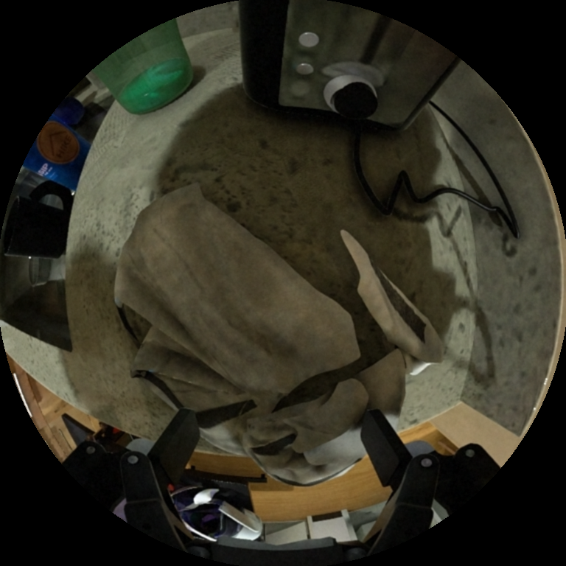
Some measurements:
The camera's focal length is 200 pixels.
The depth at the spot at pixel [132, 147] is 117 mm.
The spot at pixel [175, 463] is at a depth of 48 mm.
From the lens, the black power cord located at [403, 174] is about 112 mm away.
Comparing the spot at pixel [189, 377] with the spot at pixel [301, 447], the nearer to the camera is the spot at pixel [301, 447].
